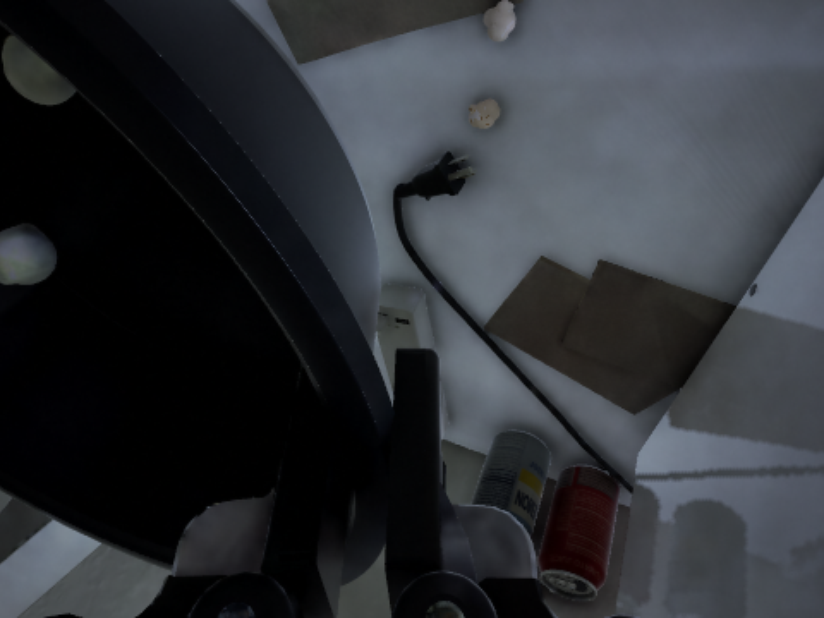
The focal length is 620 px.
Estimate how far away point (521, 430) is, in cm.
65.4
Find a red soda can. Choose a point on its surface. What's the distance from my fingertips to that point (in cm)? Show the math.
Where the fingertips would meet: at (374, 384), depth ≈ 10.9 cm
Red soda can: at (572, 529), depth ≈ 59.5 cm
Forward = object depth - fingertip depth = 59.5 - 10.9 = 48.6 cm
Right of the fingertips ≈ 14.6 cm
Down from the fingertips ≈ 19.9 cm
Straight-line distance = √(forward² + right² + down²) = √(48.6² + 14.6² + 19.9²) = 54.5 cm
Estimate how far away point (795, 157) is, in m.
0.37
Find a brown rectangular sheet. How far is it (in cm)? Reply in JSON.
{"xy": [529, 325], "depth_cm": 53.9}
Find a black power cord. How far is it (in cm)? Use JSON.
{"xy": [436, 179], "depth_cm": 44.3}
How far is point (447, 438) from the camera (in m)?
0.72
